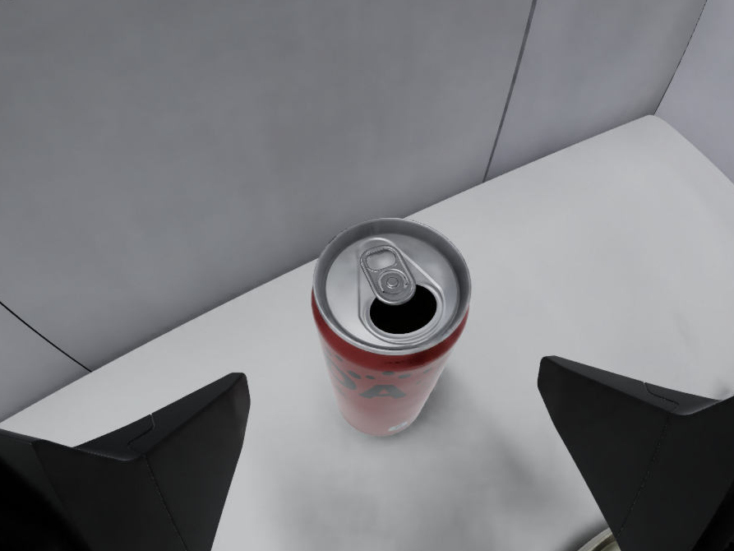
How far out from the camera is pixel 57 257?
0.181 m

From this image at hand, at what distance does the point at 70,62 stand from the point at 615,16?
0.418 m

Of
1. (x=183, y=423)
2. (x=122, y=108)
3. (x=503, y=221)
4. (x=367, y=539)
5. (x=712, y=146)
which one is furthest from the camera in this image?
(x=712, y=146)

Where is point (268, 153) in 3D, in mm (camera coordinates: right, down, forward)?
(-58, -72, 219)

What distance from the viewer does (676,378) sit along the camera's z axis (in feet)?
0.826

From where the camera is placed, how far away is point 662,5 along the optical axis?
0.916ft

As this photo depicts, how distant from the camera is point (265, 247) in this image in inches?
11.09

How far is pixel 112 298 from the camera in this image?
0.230 metres

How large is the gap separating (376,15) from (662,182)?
1.356 ft

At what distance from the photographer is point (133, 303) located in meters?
0.245

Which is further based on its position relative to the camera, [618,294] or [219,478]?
[618,294]

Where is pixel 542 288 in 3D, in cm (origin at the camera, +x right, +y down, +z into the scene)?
(14.4, 1.0, 30.0)

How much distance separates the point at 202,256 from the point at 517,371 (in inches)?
9.22

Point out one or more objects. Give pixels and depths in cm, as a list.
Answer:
- red drink can (381, 266): 13.8 cm

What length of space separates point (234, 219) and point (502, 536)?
0.877 ft

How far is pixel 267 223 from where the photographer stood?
26.4cm

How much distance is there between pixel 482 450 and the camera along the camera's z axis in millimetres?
233

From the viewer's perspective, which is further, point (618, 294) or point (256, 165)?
point (618, 294)
